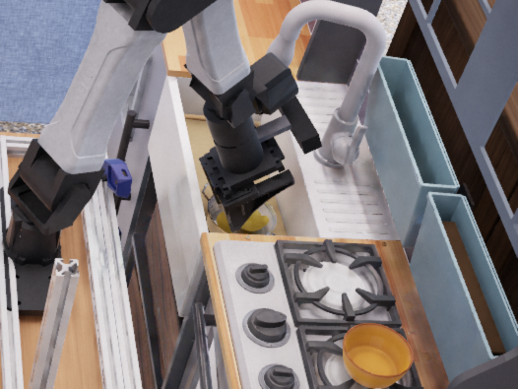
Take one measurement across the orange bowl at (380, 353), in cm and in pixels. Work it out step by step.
Real span ≈ 8.3 cm
Edge pixels: (342, 356), (413, 356)
Apparent span = 413 − 342 = 71 px
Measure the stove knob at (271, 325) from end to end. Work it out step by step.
Real span ≈ 4.7 cm
Edge pixels: (247, 325), (286, 325)
Apparent span = 286 − 247 = 39 px
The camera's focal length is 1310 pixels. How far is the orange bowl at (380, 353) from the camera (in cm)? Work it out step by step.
Depth = focal length × real span / apparent span = 1310 × 8.3 / 71 = 153.1 cm
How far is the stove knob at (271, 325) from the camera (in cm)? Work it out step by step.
Depth = focal length × real span / apparent span = 1310 × 4.7 / 39 = 157.9 cm
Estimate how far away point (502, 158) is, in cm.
176.6
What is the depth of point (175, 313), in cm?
189.3
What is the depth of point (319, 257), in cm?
166.8
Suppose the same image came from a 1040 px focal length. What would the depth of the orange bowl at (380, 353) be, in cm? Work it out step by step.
Depth = focal length × real span / apparent span = 1040 × 8.3 / 71 = 121.6 cm
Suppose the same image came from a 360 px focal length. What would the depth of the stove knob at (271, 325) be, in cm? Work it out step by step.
Depth = focal length × real span / apparent span = 360 × 4.7 / 39 = 43.4 cm
